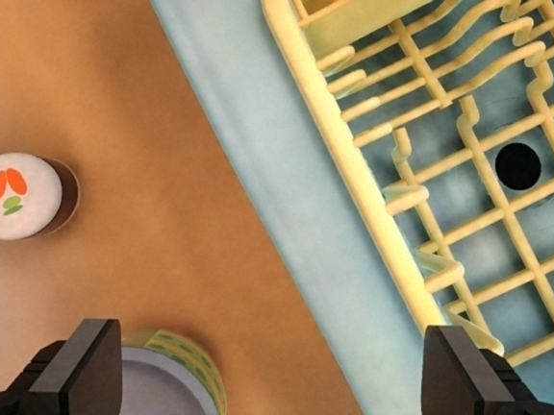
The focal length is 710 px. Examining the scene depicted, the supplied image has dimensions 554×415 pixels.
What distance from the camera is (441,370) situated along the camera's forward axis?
0.449ft

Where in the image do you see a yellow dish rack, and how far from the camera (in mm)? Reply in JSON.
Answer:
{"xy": [295, 26], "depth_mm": 202}

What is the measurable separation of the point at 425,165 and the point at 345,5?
0.08 metres

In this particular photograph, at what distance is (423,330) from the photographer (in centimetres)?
20.3

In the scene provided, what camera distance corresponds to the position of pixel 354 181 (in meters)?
0.20

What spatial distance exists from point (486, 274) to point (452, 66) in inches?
3.07

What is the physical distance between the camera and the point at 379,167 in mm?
264

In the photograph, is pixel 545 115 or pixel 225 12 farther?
pixel 545 115

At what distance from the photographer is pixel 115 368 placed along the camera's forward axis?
14.8cm

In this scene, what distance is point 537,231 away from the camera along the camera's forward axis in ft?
0.87

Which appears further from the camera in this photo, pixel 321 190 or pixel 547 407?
pixel 321 190

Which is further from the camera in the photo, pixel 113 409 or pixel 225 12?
pixel 225 12

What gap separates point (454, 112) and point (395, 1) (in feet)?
0.19

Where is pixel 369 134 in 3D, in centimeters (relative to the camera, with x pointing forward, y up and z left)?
(20.1, 2.1, -2.6)

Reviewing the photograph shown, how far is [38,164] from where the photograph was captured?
0.847 feet

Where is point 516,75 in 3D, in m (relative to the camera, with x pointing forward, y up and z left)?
(0.265, 0.049, -0.088)

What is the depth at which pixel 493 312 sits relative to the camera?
0.869ft
